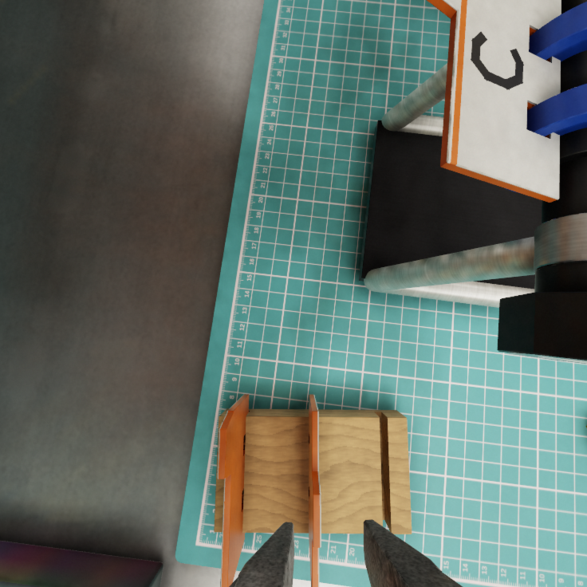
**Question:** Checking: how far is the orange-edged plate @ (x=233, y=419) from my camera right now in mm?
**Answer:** 130

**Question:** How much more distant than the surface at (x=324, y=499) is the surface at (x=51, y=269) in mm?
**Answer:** 41

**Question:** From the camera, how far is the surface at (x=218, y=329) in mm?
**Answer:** 182

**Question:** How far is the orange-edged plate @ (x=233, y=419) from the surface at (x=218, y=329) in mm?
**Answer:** 64

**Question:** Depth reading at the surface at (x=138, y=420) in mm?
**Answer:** 178

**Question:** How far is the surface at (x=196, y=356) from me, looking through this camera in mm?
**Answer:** 183

